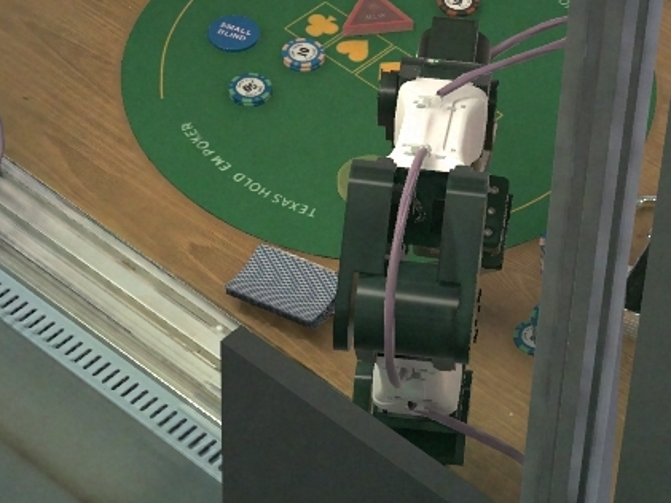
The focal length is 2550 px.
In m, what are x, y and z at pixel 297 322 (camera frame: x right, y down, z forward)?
(-0.031, 0.058, 2.082)

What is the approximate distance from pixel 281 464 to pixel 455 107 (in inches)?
24.38

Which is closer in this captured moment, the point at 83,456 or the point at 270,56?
the point at 83,456

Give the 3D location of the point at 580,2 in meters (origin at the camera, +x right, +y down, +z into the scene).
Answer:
(0.105, -0.107, 1.092)

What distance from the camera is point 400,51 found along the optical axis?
2.357m

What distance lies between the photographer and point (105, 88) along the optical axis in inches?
91.40

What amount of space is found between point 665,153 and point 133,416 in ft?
3.330

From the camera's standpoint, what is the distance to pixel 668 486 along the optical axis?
1236 millimetres

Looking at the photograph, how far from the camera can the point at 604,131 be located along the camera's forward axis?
1.128 m

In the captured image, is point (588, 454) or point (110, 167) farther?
point (110, 167)

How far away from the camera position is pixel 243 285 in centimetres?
209.8

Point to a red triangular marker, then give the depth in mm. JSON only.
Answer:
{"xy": [368, 21], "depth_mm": 2368}

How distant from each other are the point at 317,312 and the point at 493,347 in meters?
0.150

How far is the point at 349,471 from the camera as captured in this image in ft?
3.786

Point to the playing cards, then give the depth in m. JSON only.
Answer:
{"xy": [311, 295], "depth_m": 2.095}

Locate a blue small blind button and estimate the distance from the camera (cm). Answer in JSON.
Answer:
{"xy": [236, 38], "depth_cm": 236.0}

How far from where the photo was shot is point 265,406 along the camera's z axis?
117.6 centimetres

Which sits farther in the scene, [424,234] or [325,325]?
[325,325]

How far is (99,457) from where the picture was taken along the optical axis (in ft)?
6.643

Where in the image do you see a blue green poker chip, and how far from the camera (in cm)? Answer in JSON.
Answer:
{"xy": [255, 85], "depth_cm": 231.3}

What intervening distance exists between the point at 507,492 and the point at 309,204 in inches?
13.91
